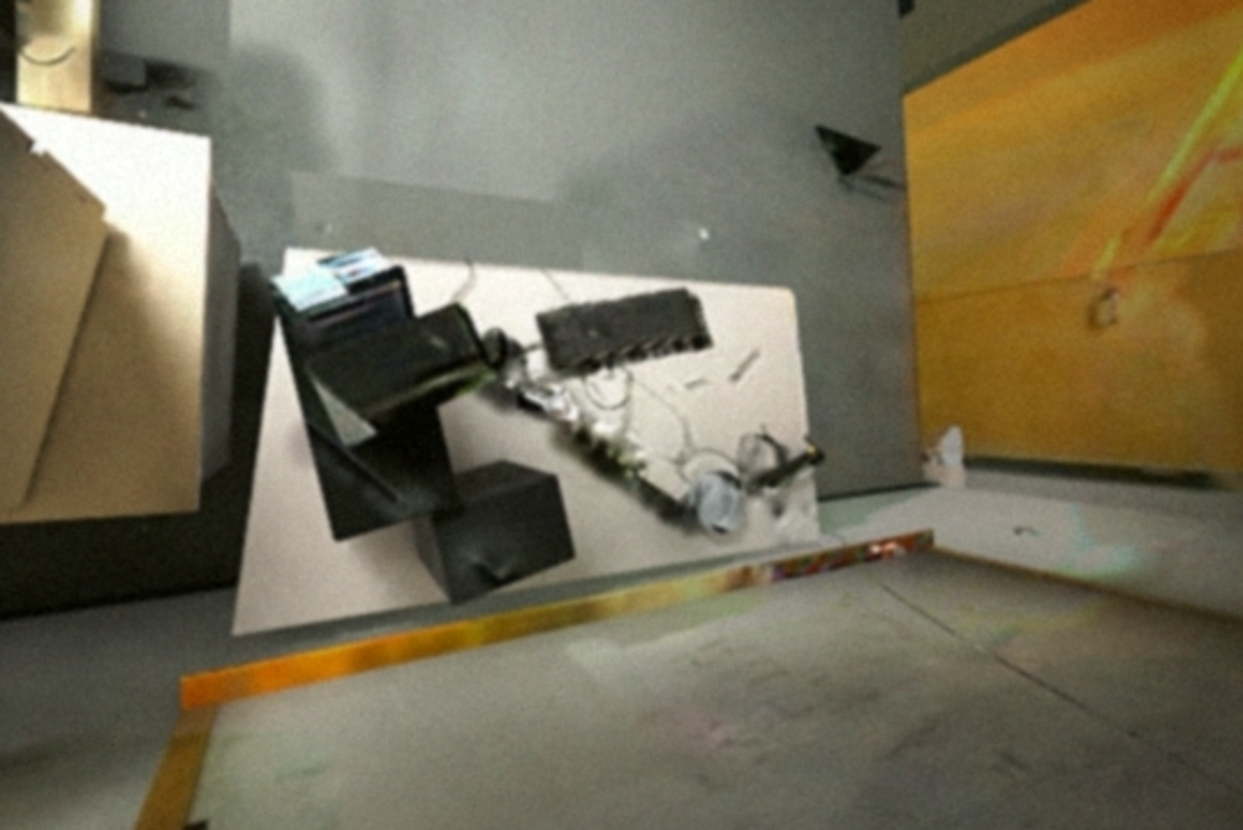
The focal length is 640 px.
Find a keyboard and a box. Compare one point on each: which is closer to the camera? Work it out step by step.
Keyboard: at (661, 317), depth ≈ 170.2 cm
Box: at (382, 375), depth ≈ 89.2 cm
Comparison: 89.2 < 170.2
Closer to the camera: box
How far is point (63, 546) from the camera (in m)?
1.649
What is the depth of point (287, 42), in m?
1.974
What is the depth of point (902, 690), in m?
1.018
